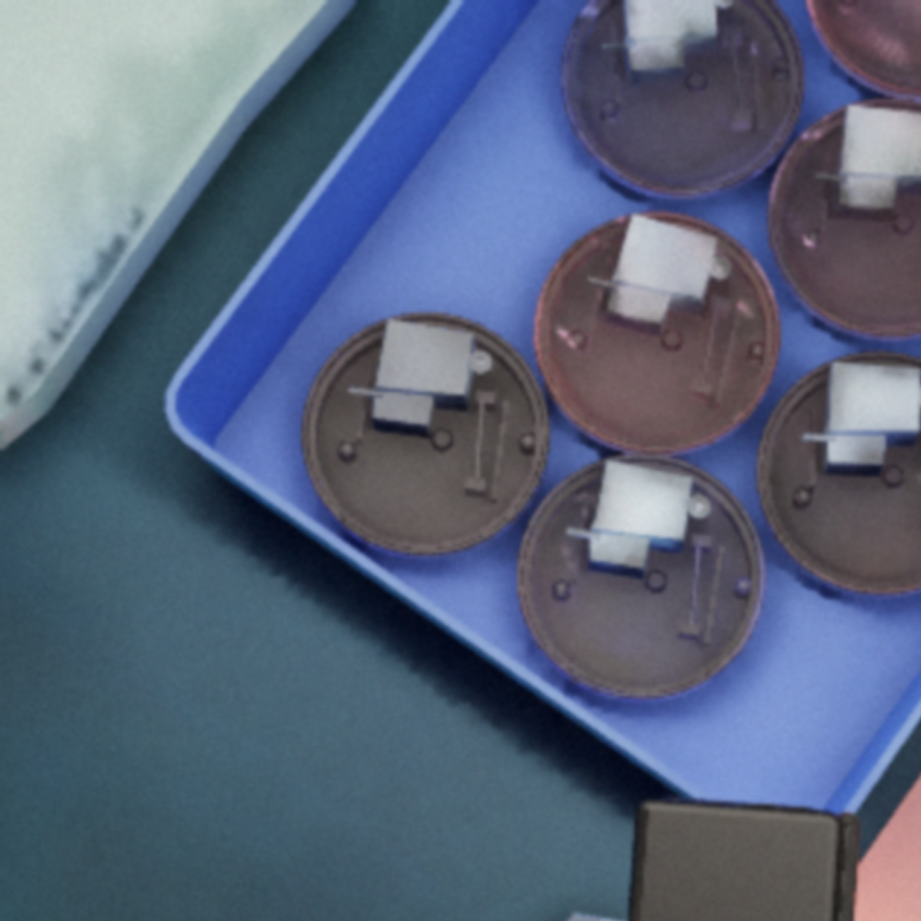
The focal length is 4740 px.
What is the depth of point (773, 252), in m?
1.237
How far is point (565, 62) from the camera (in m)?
1.243
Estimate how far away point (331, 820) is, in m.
1.230
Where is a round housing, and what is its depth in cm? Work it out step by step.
Pixel: (852, 489)
Opposite edges: (878, 350), (878, 599)
Apparent size = 599 - 350 = 249 px
Real size ~ 6.6 cm
Depth = focal length * real size / apparent size = 4740 * 6.6 / 249 = 125.6 cm
